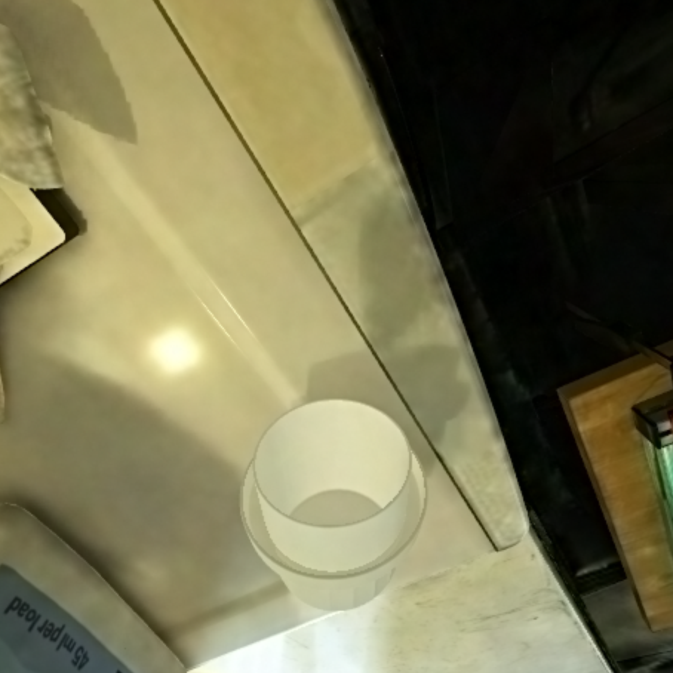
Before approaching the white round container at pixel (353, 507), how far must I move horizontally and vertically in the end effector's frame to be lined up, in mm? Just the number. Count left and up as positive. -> (-4, -28)
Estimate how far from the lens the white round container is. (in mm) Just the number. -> 184
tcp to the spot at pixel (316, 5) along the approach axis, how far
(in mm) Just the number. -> 75
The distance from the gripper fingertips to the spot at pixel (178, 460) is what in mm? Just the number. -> 131
